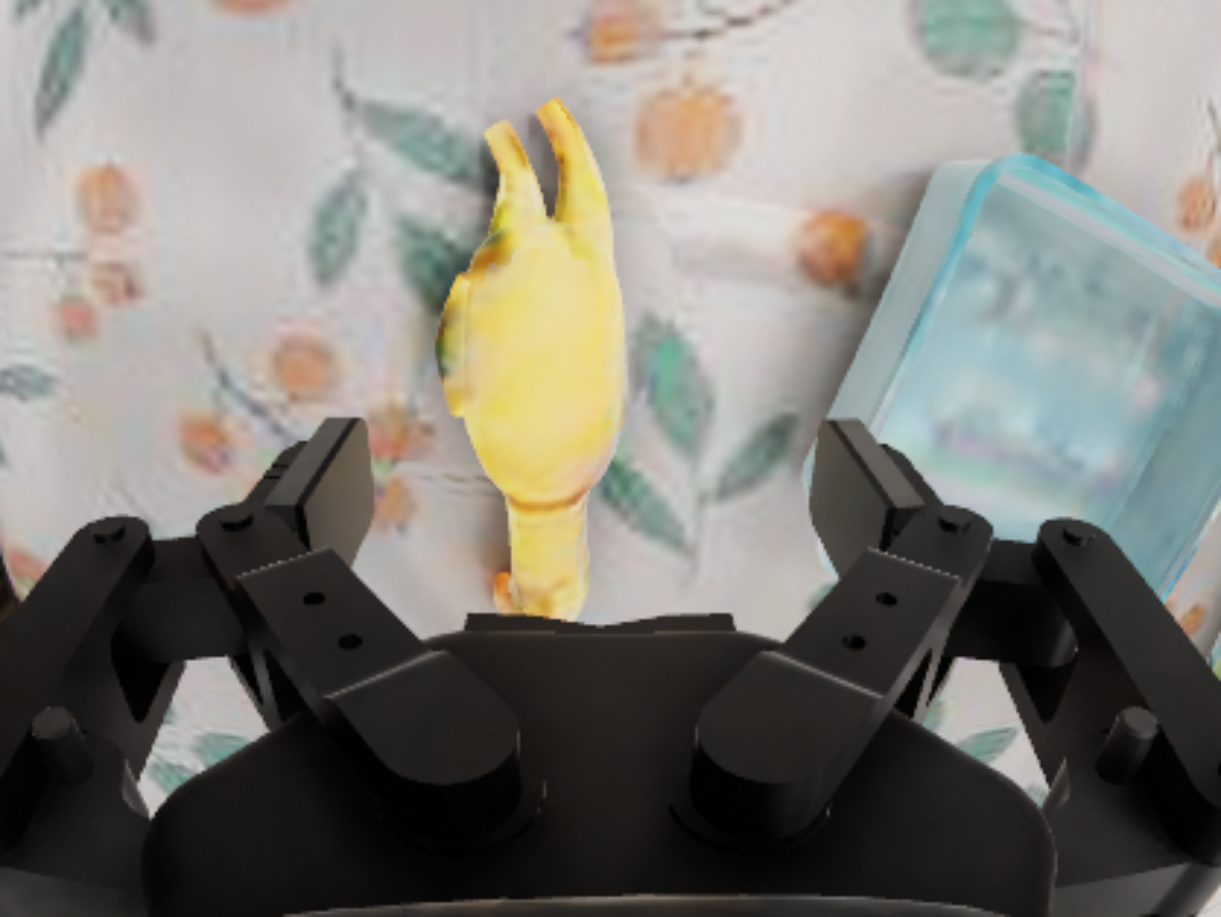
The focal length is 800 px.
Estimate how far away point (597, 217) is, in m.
0.19
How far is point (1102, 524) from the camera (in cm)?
23.2
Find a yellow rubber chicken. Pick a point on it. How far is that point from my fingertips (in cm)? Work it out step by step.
Where the fingertips would meet: at (592, 453), depth: about 15.5 cm
Yellow rubber chicken: at (553, 287), depth: about 17.9 cm
Ahead = object depth - fingertip depth = 17.9 - 15.5 = 2.4 cm
Right of the fingertips: about -0.8 cm
Down from the fingertips: about -3.4 cm
Distance = sqrt(ahead^2 + right^2 + down^2) = sqrt(2.4^2 + (-0.8)^2 + (-3.4)^2) = 4.2 cm
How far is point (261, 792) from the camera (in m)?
0.06
